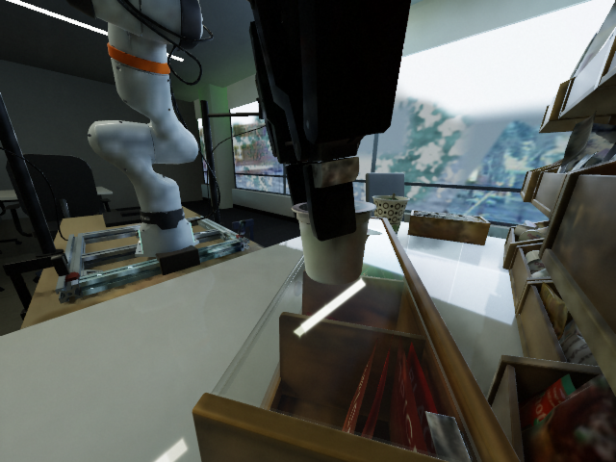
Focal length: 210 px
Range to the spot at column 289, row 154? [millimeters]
~134mm

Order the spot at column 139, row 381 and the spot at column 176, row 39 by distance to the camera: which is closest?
the spot at column 139, row 381

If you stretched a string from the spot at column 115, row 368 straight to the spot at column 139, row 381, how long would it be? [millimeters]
~34mm

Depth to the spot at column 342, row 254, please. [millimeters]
~116mm

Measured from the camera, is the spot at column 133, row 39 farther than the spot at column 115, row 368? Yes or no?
yes

